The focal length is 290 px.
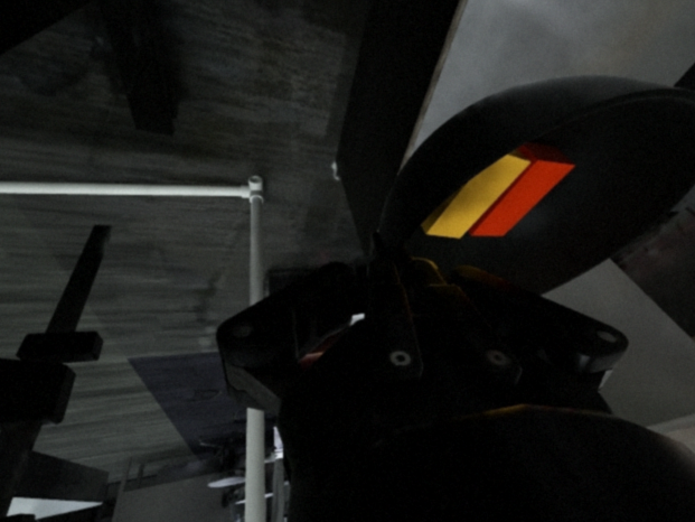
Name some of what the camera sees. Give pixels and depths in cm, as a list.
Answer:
- orange toy brick [529, 187]: 17.7 cm

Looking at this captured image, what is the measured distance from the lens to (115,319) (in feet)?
4.420

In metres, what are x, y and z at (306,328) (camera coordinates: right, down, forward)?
(-0.015, 0.025, 0.107)

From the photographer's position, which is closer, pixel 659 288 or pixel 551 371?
pixel 551 371

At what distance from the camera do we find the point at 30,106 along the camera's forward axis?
67.1 cm

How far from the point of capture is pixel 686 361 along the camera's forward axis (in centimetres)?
29.5

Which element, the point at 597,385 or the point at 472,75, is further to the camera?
the point at 472,75

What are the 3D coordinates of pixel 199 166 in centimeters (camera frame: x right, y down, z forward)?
(-43.8, -28.0, 85.7)

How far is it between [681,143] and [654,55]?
0.896ft

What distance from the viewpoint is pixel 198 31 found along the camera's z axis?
24.59 inches

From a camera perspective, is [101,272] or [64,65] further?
[101,272]

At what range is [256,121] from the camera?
0.789m

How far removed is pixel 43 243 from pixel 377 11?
4.004 feet

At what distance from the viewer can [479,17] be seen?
23.8 cm

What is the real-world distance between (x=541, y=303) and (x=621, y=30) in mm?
343

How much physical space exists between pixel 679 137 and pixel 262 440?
25.58 inches

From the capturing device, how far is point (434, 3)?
1.332ft

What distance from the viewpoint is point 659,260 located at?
0.997 meters
